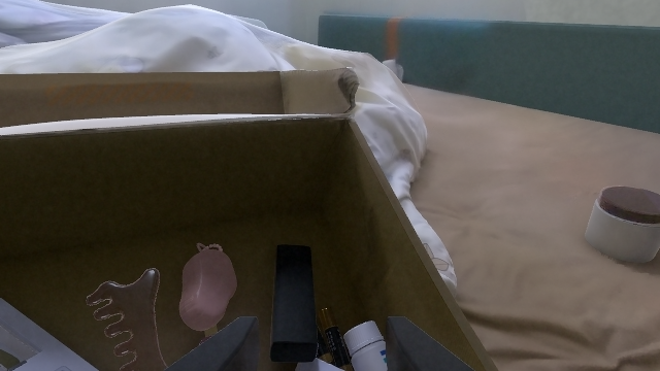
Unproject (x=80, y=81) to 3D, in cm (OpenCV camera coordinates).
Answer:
(-23.0, -9.6, 33.3)

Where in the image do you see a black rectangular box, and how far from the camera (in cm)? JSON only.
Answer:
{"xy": [291, 296], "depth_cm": 22.9}

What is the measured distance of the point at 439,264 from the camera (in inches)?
12.95

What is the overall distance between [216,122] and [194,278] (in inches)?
3.85

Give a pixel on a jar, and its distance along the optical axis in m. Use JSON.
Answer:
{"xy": [620, 240], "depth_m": 0.383}

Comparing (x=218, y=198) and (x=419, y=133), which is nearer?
(x=218, y=198)

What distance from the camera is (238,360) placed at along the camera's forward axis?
2.63 inches

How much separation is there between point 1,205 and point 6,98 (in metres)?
0.166

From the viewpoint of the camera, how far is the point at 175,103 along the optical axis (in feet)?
1.196

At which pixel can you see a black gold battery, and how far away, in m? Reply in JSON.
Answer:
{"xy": [335, 343], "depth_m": 0.239}

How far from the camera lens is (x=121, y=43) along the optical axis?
1.393ft

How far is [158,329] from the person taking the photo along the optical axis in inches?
9.04

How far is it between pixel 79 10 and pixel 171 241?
85.8cm

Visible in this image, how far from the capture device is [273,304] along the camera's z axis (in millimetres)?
225

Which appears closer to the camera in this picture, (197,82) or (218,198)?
(218,198)

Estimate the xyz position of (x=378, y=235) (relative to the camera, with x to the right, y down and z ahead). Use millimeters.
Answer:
(31, 32, 230)

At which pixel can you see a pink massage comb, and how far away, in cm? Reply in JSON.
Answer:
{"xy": [131, 301], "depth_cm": 22.9}

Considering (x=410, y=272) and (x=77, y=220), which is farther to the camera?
(x=77, y=220)

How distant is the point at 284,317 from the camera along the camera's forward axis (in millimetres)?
214

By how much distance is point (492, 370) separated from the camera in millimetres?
160

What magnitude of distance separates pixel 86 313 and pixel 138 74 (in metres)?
0.229
